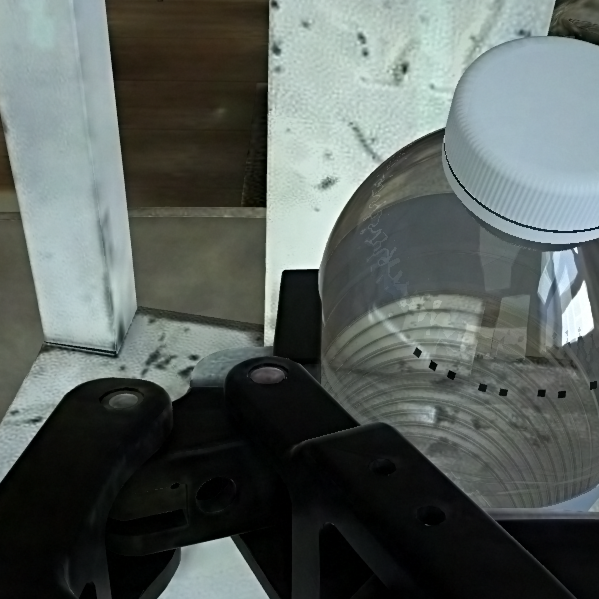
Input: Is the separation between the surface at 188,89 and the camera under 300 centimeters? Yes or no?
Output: Yes.
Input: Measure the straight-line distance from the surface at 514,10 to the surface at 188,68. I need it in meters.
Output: Looks like 1.718 meters.
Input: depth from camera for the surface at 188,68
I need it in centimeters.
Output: The surface at 188,68 sits about 190.6 centimeters away.
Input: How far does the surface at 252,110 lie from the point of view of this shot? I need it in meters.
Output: About 1.770 meters.
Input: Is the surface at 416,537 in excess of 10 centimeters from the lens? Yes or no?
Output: No.
